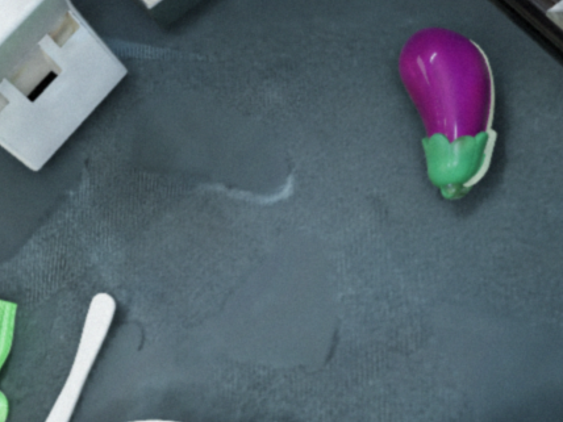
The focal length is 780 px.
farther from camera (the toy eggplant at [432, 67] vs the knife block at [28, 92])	The knife block.
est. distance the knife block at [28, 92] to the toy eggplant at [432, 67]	22.2 cm.
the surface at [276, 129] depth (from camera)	39.3 cm.
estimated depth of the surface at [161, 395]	35.9 cm.
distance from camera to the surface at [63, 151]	41.9 cm.
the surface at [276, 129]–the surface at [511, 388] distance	16.7 cm.
